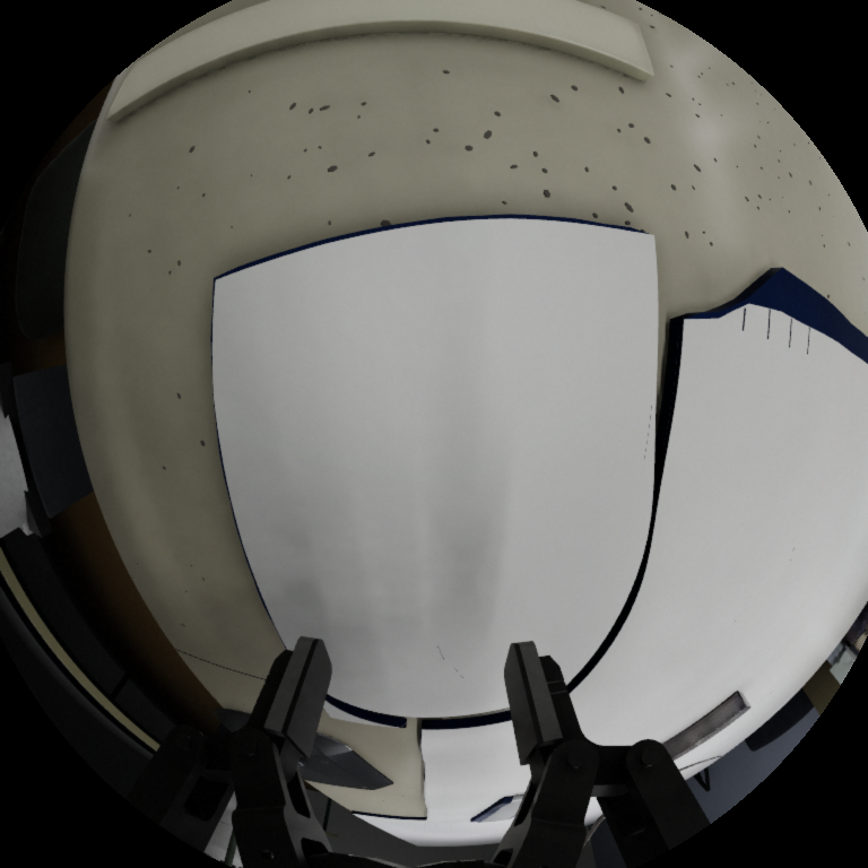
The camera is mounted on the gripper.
Q: By how much, and which way, is the point at x=370, y=700 off to the side of the gripper?
A) left 3.6 cm
B) right 3.6 cm
A: A
Q: By how much, and which way, is the point at x=476, y=97 off to the side of the gripper?
A) right 2.2 cm
B) left 2.2 cm
A: A
Q: By how much, and which way, is the point at x=269, y=211 off to the side of the gripper?
A) right 5.8 cm
B) left 5.8 cm
A: B
Q: What's the approach distance from the fingertips to the point at x=269, y=211?
A) 11.3 cm
B) 5.3 cm
A: B
Q: how far forward must the claw go to be level with the point at x=476, y=97
A) 11.2 cm
B) 5.1 cm
C) 2.3 cm
A: B
Q: After going 10 cm forward, am I still short of the point at x=370, y=700?
A) No
B) Yes
A: A
